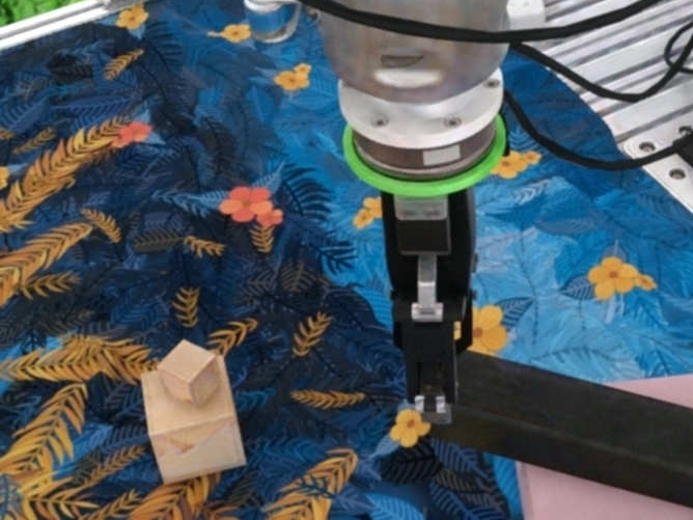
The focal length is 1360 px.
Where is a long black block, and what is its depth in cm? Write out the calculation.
Position in the image: (508, 390)
Opposite edges: (632, 491), (656, 398)
Span in the image = √((656 − 632)² + (491 − 398)²) = 96 px
True span ≈ 6.3 cm
Distance = focal length × true span / span in the image = 1360 × 6.3 / 96 = 89.2 cm
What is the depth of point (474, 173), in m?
0.735
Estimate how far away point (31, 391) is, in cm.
105.7
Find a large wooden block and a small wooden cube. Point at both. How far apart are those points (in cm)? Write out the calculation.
Large wooden block: at (211, 428), depth ≈ 96.7 cm
Small wooden cube: at (193, 383), depth ≈ 95.3 cm
Offset in the image plane ≈ 3.5 cm
Depth offset = 96.7 − 95.3 = 1.4 cm
Total distance = √(offset in the image plane² + depth offset²) = √(3.5² + 1.4²) = 3.8 cm
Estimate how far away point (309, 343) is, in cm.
109.4
